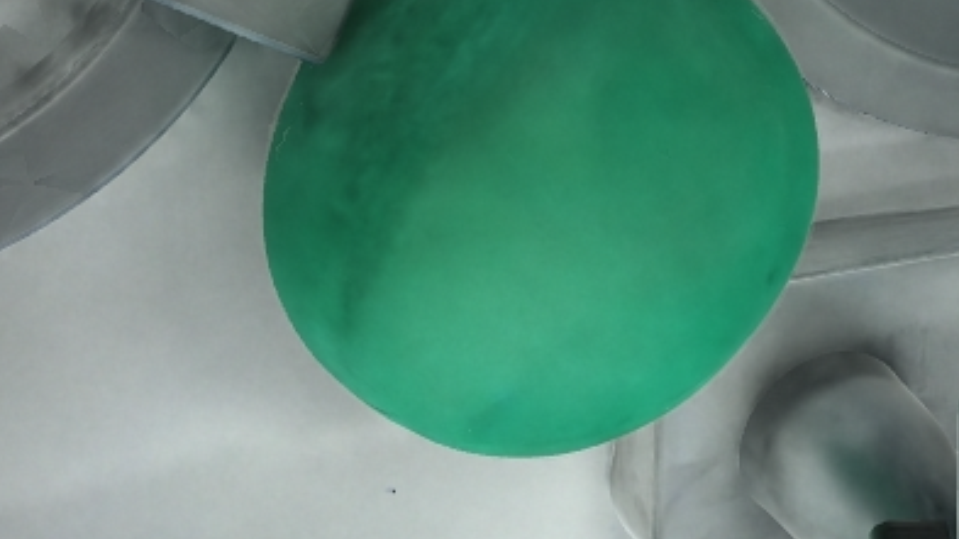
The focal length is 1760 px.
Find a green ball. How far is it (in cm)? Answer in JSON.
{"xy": [579, 54], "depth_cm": 18.9}
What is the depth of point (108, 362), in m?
0.23
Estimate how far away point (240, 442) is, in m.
0.25
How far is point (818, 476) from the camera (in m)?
0.25
